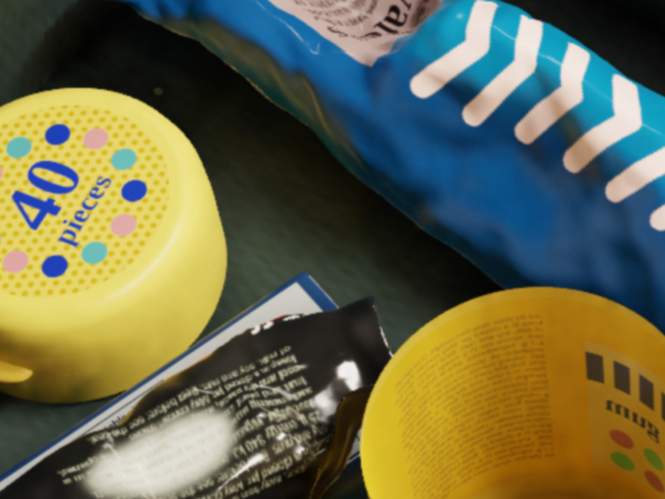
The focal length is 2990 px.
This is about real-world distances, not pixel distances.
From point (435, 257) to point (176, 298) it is 5.1 cm.
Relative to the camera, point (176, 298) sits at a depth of 52.8 cm.
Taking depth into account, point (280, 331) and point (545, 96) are 6.2 cm apart.
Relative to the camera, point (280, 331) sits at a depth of 50.0 cm.
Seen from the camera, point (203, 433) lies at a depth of 48.5 cm.
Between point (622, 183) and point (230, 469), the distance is 8.3 cm.
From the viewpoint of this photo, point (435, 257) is 54.7 cm away.
